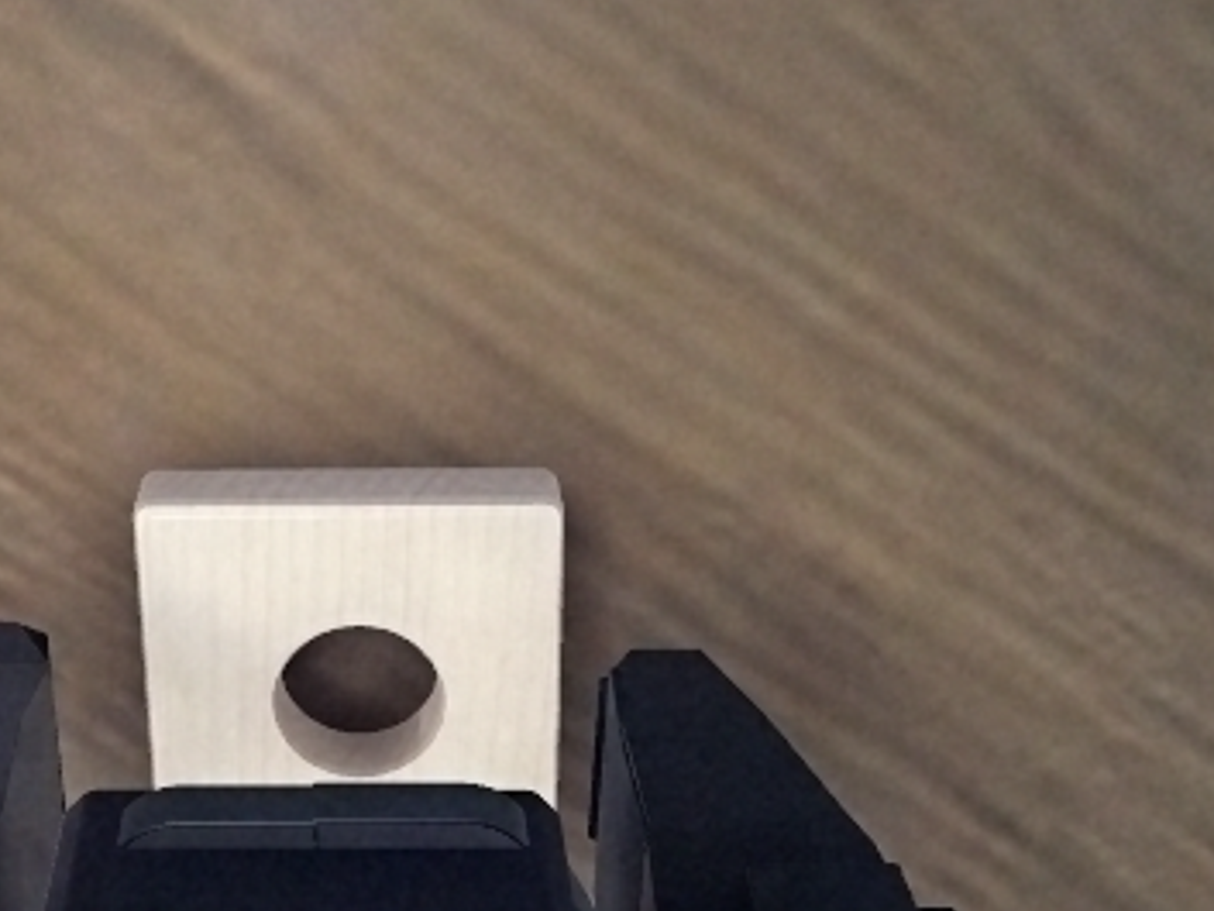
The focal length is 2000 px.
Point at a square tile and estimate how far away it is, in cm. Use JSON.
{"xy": [503, 527], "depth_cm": 19.7}
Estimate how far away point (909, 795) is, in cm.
22.0
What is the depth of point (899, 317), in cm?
19.7
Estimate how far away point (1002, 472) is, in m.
0.204
